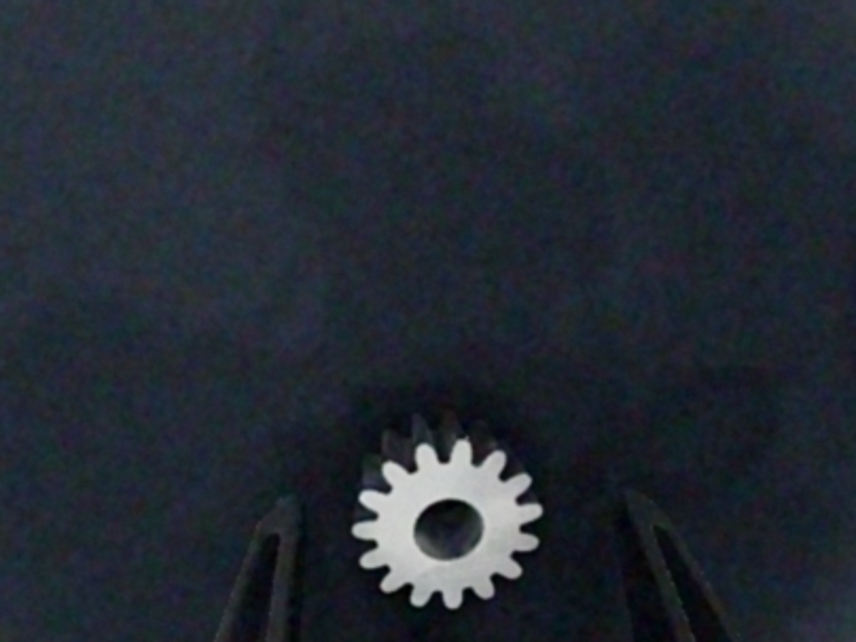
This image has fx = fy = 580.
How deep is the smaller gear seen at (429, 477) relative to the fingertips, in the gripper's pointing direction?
0.8cm.
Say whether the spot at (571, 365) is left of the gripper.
Nope.
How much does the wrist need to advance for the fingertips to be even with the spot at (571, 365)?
4.0cm.
